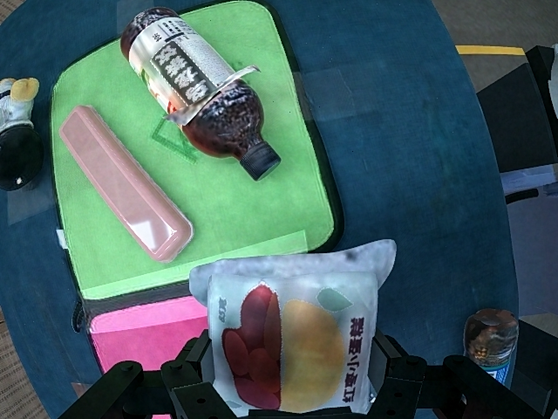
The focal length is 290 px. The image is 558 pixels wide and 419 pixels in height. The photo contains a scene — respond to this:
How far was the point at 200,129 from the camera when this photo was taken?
19.5cm

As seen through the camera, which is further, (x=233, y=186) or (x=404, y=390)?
(x=233, y=186)

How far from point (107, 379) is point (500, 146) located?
522 millimetres

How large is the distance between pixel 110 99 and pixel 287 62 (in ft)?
0.63

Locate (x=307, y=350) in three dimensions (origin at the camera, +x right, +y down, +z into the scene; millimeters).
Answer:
(12, 62, 115)

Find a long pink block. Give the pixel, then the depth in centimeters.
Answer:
(89, 140), 23.1 centimeters

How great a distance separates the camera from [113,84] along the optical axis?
25.7 cm

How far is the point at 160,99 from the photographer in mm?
206

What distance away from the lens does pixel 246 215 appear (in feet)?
0.83

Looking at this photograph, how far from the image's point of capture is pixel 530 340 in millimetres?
385

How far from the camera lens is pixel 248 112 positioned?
197 millimetres

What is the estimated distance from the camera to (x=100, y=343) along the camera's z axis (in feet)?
0.85

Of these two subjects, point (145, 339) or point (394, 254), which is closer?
point (394, 254)

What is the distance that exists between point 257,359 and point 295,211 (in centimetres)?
15.2

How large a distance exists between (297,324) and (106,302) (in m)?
0.24

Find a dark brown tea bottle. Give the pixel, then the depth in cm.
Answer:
(204, 75), 19.0 cm

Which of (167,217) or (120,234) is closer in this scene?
(167,217)

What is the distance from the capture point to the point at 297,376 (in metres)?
0.12

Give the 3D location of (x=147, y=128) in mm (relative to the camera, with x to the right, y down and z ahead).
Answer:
(-130, -80, 256)
